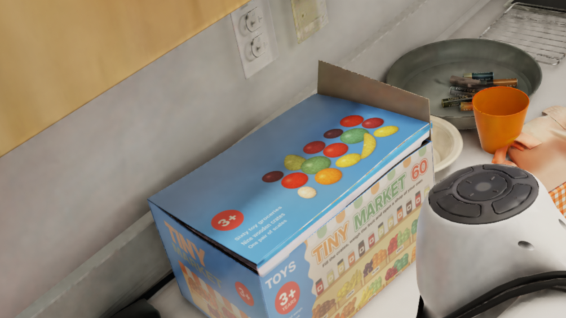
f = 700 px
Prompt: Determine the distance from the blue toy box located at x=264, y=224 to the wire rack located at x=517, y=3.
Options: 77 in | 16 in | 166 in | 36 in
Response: 36 in

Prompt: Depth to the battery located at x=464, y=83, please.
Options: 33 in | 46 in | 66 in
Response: 46 in

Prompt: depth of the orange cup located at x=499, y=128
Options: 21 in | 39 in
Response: 39 in

